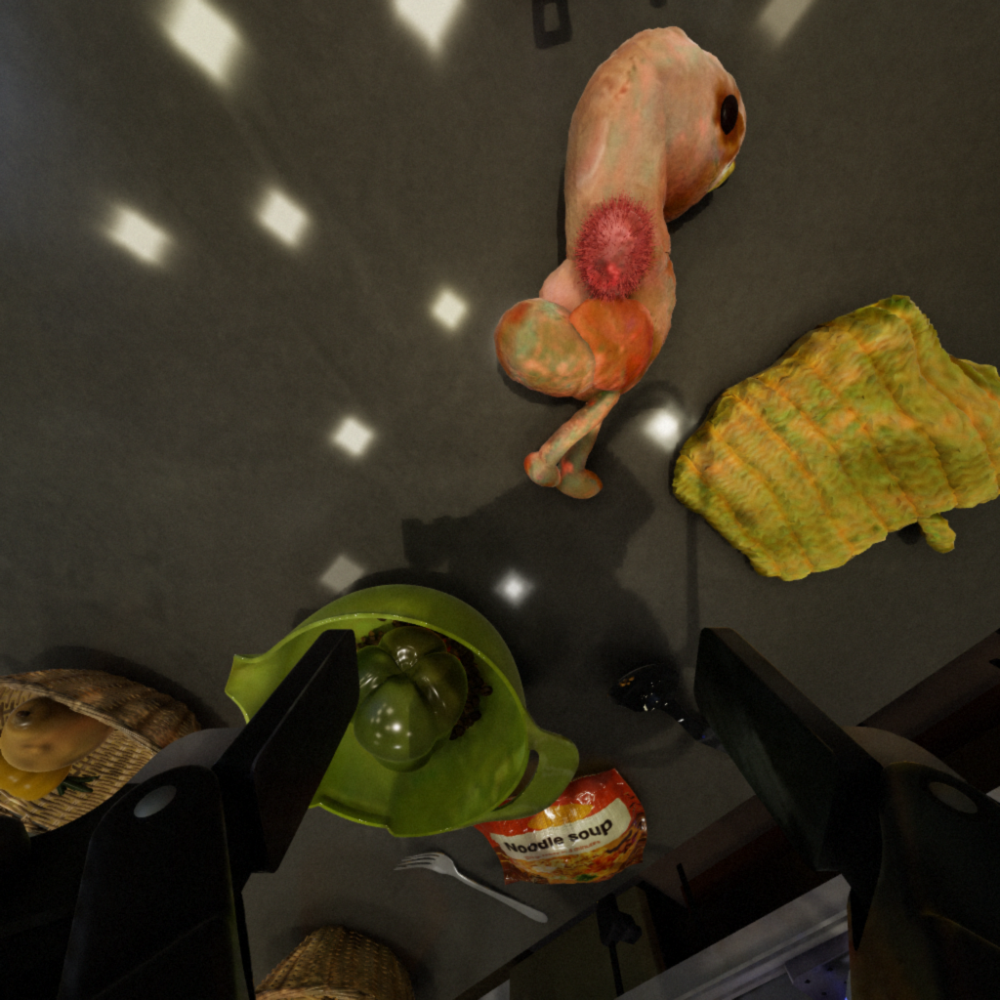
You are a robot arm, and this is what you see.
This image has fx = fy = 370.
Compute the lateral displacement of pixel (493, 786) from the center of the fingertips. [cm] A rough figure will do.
left: 1

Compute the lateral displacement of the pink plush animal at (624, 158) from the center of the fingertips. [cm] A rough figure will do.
right: 5

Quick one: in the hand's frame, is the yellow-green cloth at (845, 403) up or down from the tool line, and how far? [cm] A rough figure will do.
up: 7

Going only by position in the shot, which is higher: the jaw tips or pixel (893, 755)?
the jaw tips

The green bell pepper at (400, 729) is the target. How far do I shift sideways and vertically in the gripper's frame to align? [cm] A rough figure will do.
left: 7, then down: 13

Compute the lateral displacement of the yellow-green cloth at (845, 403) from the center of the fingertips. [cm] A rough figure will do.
right: 20

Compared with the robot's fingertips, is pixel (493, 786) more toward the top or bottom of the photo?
bottom

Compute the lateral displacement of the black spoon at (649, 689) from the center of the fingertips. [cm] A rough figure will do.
right: 13

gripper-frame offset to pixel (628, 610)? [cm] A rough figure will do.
right: 10, then down: 10, then forward: 19

